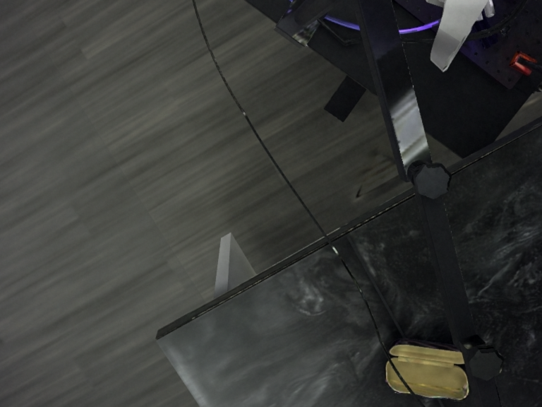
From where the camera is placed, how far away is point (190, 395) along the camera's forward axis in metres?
2.205

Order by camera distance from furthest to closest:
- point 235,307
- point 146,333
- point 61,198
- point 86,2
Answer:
1. point 146,333
2. point 61,198
3. point 86,2
4. point 235,307

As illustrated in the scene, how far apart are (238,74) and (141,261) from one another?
2.515ft

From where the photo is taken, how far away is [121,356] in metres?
2.153

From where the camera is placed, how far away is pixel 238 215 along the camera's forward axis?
2.063 metres

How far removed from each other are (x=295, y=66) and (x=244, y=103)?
21.7 cm

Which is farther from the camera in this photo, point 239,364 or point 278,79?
point 278,79

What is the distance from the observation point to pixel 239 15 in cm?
191.6

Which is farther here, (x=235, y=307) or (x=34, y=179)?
(x=34, y=179)

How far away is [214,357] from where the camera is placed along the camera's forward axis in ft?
3.356

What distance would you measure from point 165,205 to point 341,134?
680mm

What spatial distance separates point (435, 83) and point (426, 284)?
13.91 inches

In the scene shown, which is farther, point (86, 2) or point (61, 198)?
point (61, 198)

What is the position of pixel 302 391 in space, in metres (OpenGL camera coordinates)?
(0.058, -0.347, -1.048)

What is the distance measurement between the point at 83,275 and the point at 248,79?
3.076 ft

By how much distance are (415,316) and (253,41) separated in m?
1.225

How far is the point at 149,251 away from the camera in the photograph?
2.072 meters

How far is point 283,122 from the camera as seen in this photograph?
78.81 inches

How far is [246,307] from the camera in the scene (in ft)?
3.304

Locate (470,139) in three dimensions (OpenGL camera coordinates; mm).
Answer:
(356, 114, -1026)

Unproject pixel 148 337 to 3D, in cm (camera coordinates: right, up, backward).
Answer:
(-46.8, -51.1, -214.3)

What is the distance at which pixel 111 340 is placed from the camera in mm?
2137

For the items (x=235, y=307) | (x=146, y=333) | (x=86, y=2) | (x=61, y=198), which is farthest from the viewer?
(x=146, y=333)
